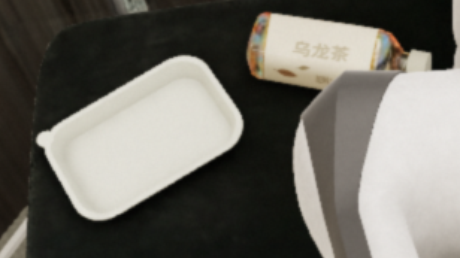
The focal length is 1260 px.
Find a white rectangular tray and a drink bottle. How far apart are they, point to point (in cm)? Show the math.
White rectangular tray: at (91, 164), depth ≈ 131.1 cm
Drink bottle: at (317, 61), depth ≈ 127.1 cm
Gap across the image ≈ 25.6 cm
Depth gap = 131.1 - 127.1 = 4.0 cm
Total distance = √(gap across the image² + depth gap²) = √(25.6² + 4.0²) = 25.9 cm
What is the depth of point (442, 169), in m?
0.568
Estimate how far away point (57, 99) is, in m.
1.368
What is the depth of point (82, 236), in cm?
126.7
